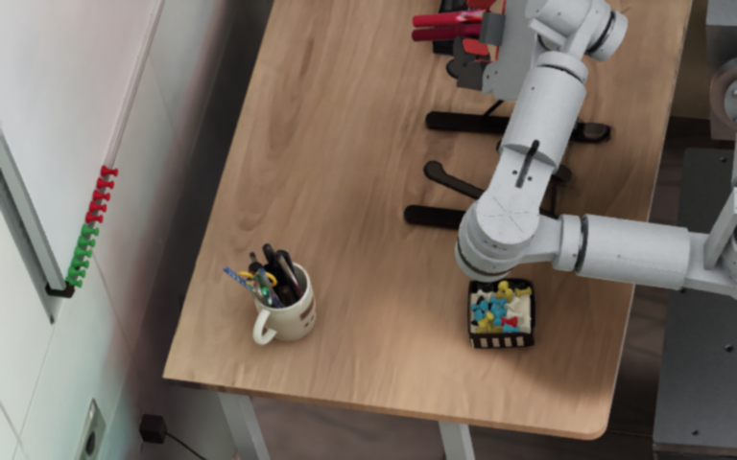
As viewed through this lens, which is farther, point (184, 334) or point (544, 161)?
point (184, 334)

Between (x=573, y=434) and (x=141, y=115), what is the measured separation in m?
0.76

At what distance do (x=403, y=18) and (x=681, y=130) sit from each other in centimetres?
89.4

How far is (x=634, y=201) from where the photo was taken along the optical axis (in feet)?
12.63

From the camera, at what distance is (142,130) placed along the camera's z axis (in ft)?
12.84

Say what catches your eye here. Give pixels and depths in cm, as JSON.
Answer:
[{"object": "black folding laptop stand", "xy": [436, 119], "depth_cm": 395.2}, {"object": "grey wall socket", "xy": [100, 442], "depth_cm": 386.2}, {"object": "white mug", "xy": [299, 320], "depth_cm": 375.3}]

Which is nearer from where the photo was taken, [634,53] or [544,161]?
[544,161]

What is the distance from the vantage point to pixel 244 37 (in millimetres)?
4367

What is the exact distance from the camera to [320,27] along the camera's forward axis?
4.08 metres

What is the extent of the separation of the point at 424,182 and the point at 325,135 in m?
0.17

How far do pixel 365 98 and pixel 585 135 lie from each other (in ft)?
1.07

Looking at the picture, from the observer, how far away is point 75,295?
145.98 inches

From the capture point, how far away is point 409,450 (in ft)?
14.90

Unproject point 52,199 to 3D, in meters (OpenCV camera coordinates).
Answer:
(-0.394, -0.038, 3.516)

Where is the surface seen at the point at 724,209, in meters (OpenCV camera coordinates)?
(0.409, -0.024, 3.243)

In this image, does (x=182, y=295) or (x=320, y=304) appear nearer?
(x=320, y=304)

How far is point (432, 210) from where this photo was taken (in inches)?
152.35

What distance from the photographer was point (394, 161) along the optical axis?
393.8 cm
